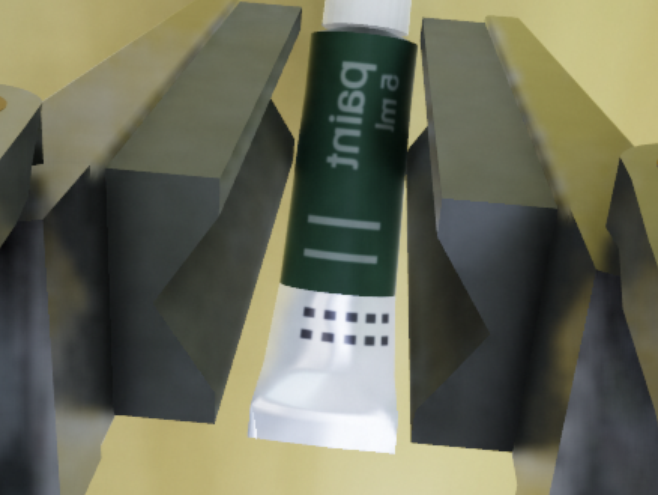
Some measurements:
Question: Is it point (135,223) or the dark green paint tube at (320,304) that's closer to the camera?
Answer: point (135,223)

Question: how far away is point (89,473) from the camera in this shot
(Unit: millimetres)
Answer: 67mm

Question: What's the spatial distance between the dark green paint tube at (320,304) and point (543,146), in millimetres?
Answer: 54mm

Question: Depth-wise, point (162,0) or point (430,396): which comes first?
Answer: point (430,396)

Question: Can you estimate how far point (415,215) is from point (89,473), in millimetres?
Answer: 48mm

